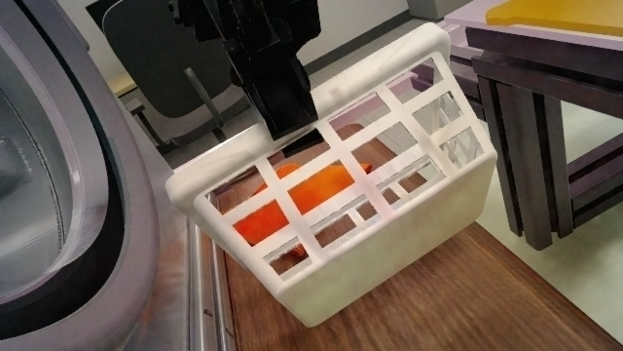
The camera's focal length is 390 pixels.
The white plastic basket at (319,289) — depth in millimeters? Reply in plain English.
Looking through the camera, the white plastic basket at (319,289) is about 165 millimetres away.

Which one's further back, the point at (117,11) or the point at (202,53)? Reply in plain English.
Between the point at (117,11) and the point at (202,53), the greater distance from the camera belongs to the point at (202,53).

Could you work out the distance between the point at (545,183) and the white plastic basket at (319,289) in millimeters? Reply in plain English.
In the real scene, the point at (545,183) and the white plastic basket at (319,289) are separated by 268 millimetres, point to point.

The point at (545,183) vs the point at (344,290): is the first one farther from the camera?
yes

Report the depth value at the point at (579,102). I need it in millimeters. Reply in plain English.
The point at (579,102) appears at a camera distance of 222 millimetres.

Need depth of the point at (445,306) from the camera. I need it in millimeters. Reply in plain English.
The depth of the point at (445,306) is 210 millimetres.

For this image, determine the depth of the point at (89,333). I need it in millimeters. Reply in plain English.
Looking through the camera, the point at (89,333) is about 111 millimetres away.

